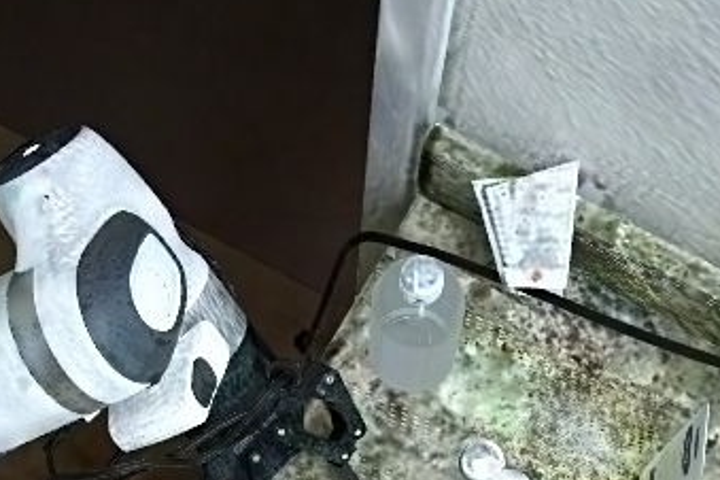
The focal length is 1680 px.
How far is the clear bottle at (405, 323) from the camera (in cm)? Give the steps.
Physical span ≈ 6.2 cm
Edges: (369, 319), (460, 329)
Span in pixels = √((460 − 369)² + (329 − 319)²) = 92 px
Depth = focal length × physical span ÷ span in pixels = 1680 × 6.2 ÷ 92 = 113.2 cm
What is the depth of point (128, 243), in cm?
96.3
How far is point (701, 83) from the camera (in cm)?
99.3
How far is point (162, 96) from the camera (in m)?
2.295
